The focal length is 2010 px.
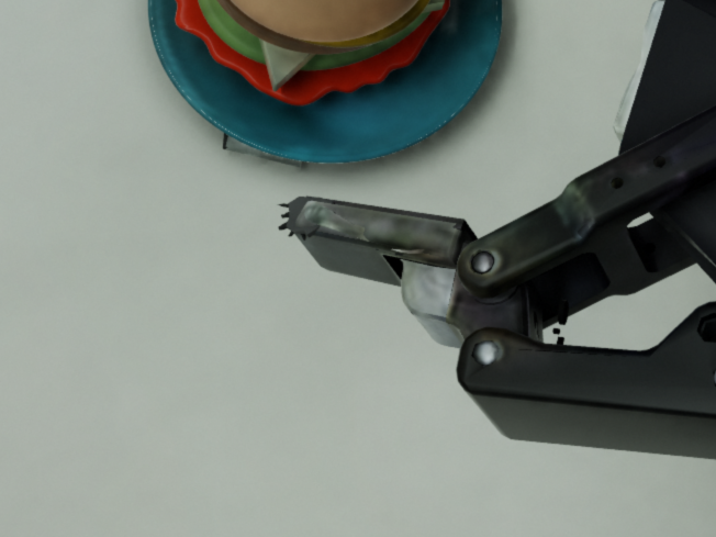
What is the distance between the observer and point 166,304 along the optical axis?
54.6 cm

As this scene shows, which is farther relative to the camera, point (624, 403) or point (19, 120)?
point (19, 120)

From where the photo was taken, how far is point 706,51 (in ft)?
1.30

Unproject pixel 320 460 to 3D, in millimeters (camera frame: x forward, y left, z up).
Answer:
(532, 10, -50)

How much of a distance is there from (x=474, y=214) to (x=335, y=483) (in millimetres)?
85

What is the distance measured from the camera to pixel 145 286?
54.7 cm

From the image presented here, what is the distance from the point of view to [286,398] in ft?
1.76

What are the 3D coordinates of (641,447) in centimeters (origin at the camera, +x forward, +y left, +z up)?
(38.8, -5.5, -3.5)

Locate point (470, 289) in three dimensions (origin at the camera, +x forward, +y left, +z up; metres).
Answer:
(0.391, -0.022, -0.004)

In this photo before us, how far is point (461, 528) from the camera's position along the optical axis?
1.729 feet

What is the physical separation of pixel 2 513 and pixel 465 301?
0.18 meters

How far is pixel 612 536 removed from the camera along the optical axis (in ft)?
1.73

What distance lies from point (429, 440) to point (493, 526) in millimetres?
28

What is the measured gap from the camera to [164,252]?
1.807 ft

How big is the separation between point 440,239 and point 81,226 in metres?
0.18

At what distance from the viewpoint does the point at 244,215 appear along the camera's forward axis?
55.5 centimetres

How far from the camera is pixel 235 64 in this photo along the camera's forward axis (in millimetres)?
551

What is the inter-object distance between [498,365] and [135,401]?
177 millimetres

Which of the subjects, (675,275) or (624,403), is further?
(675,275)

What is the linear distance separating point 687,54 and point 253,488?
0.621 ft
